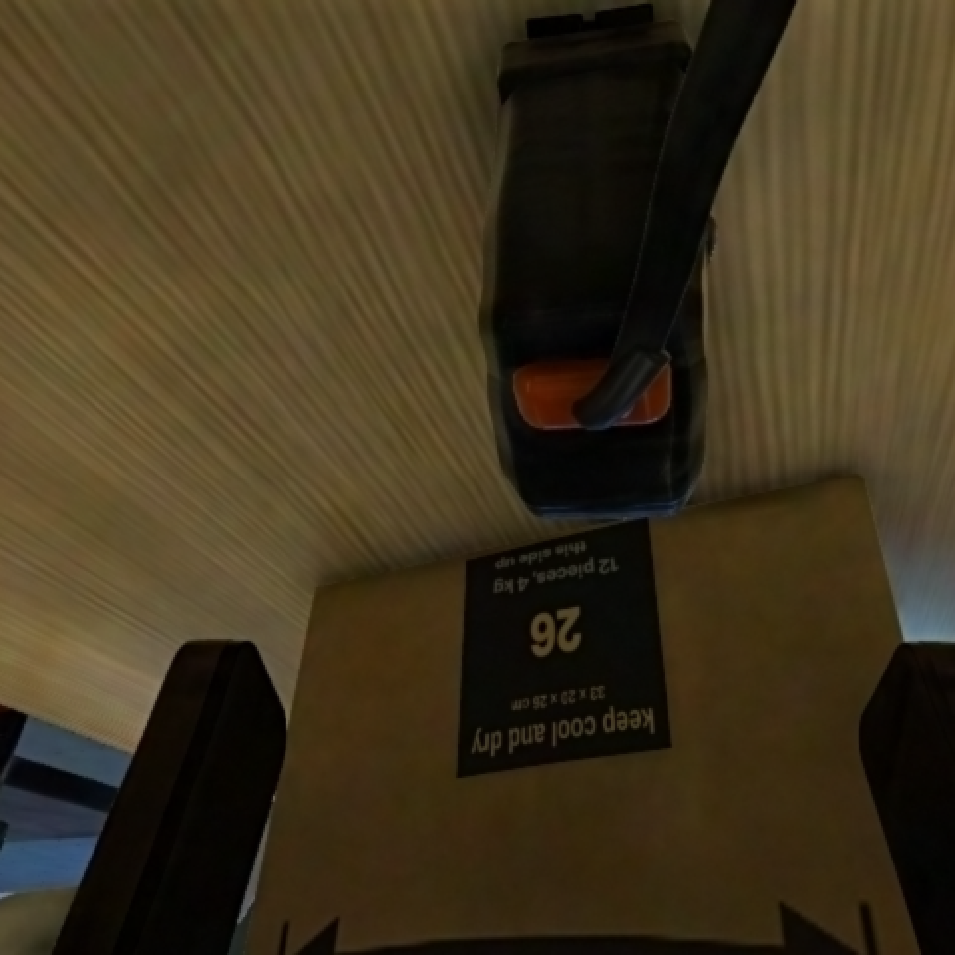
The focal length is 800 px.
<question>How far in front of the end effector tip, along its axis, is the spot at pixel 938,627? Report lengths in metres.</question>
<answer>The spot at pixel 938,627 is 0.146 metres ahead.</answer>
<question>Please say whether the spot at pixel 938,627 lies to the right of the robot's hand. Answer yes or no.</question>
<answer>yes</answer>
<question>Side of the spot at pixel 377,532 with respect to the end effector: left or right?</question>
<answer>I'd say left.</answer>
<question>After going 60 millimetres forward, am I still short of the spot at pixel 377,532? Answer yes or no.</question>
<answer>yes</answer>
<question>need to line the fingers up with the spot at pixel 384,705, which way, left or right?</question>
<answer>The spot at pixel 384,705? left.</answer>
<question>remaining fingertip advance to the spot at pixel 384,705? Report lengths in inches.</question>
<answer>3.1 inches from the fingertips.</answer>
